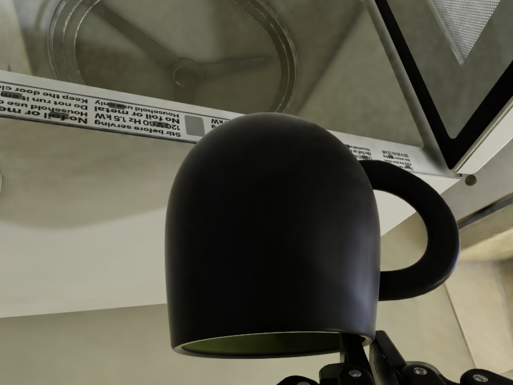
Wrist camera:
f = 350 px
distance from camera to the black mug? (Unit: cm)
12.8

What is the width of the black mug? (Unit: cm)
13.2

